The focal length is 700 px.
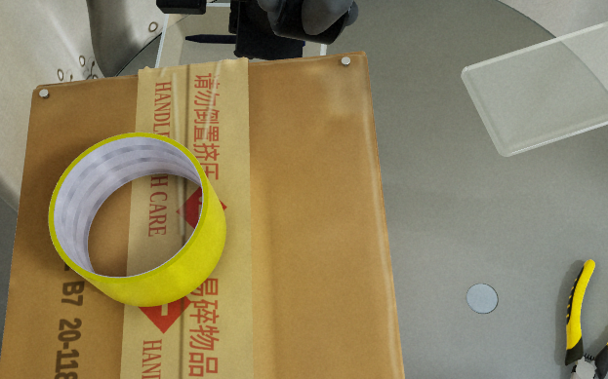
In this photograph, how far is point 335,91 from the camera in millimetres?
430

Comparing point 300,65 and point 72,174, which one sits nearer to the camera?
point 72,174

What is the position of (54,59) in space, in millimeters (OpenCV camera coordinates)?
(-255, -133, 712)

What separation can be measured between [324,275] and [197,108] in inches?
5.30

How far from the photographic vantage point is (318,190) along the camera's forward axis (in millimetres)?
403

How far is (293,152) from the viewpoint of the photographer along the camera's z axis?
0.41 meters

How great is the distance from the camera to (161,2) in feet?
2.04

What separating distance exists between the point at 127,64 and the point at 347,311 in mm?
511

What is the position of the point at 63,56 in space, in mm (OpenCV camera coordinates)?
(-253, -141, 733)

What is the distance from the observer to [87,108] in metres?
0.44

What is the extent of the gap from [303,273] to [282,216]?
36 millimetres

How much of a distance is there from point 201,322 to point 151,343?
0.03 m

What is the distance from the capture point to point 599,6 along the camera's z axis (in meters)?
1.09

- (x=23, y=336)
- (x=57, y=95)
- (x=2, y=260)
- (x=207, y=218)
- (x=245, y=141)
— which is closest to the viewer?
(x=207, y=218)

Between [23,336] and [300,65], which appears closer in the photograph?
[23,336]

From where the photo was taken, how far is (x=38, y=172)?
1.393 ft

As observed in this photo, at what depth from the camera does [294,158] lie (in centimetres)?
41.3
